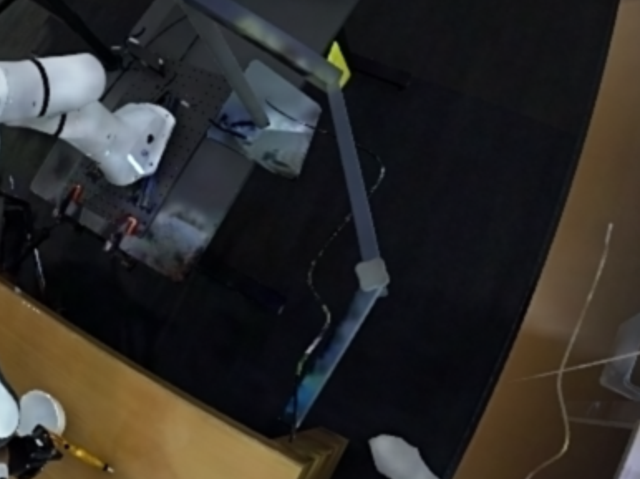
The point at (x=237, y=212) appears at a camera distance of 2.02 metres.
Measured from the camera, the point at (x=456, y=159) is 1.93 metres away.
Weighing the point at (x=360, y=415) against the point at (x=372, y=37) for camera distance, the nearer is the point at (x=360, y=415).
Between the point at (x=4, y=2) and the point at (x=188, y=319), the lens is nearest to the point at (x=4, y=2).
Seen from the camera, the point at (x=514, y=171) lies at a depth of 1.87 metres.
From the point at (x=372, y=37) to the point at (x=360, y=415) it is 1.48 metres.
